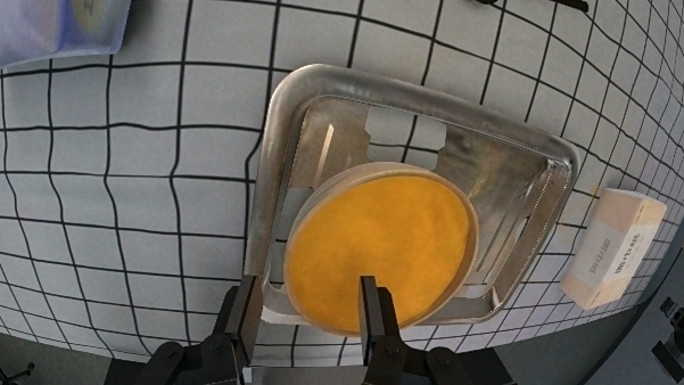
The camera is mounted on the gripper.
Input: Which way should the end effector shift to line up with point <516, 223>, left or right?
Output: Right
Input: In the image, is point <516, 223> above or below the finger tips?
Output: Above
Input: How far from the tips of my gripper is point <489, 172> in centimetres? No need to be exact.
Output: 17 centimeters
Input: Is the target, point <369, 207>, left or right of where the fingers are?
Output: Right
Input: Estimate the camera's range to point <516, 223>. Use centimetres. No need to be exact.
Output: 25 centimeters
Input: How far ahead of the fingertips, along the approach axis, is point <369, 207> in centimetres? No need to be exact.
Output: 3 centimeters
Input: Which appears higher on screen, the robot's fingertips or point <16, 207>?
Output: Point <16, 207>
